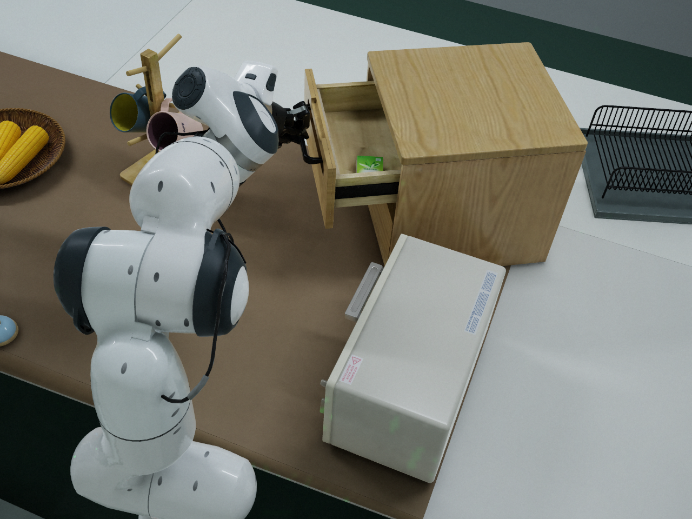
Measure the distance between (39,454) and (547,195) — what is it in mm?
1515

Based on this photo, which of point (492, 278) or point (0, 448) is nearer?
point (492, 278)

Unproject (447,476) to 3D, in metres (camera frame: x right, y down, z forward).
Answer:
(0.175, 0.372, 1.337)

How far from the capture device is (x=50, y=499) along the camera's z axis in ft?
6.681

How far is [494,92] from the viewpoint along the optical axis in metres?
1.516

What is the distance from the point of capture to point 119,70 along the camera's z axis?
204.7 cm

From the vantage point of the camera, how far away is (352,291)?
1594 mm

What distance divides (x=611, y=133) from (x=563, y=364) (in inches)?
28.93

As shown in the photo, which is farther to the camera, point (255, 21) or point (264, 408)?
point (255, 21)

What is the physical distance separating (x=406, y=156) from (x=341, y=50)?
2.923 ft

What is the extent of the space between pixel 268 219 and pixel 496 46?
60.6 cm

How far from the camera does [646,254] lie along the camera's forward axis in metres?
1.708

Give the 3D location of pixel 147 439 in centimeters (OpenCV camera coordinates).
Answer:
(-22.7, 20.6, 89.2)

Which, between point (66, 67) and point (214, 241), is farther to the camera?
point (66, 67)

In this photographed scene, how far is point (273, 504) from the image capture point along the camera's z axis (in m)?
2.060

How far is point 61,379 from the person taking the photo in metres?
1.423

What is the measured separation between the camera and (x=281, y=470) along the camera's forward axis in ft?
4.369

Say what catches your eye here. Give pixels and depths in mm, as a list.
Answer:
- white toaster oven (369, 407): 1208 mm
- wooden mug rack (156, 89): 1590 mm
